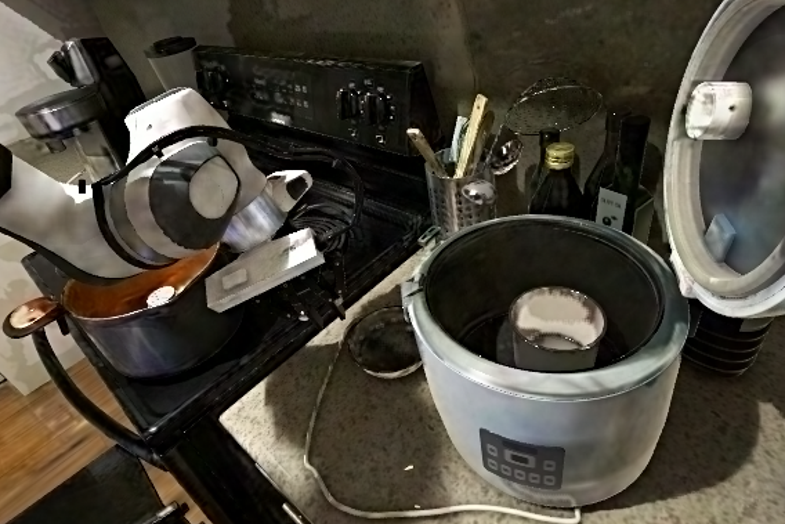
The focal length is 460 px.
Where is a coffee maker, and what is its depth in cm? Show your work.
Pixel: (100, 68)
Opposite edges: (44, 143), (133, 74)
Size in the image = sqrt((133 - 44)^2 + (143 - 74)^2) = 113 px
Actual size ≈ 30.3 cm
Depth = focal length * actual size / size in the image = 460 * 30.3 / 113 = 123.3 cm
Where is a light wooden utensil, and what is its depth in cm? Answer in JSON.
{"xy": [463, 161], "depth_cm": 78.2}
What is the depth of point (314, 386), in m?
0.680
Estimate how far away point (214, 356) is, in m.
0.712
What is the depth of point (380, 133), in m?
0.832
